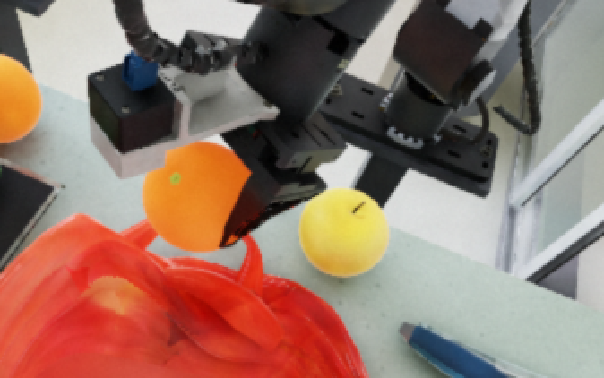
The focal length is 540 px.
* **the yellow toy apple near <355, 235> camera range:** 45 centimeters
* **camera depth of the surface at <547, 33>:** 202 centimeters
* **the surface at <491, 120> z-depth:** 188 centimeters
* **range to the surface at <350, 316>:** 48 centimeters
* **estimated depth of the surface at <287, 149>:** 29 centimeters
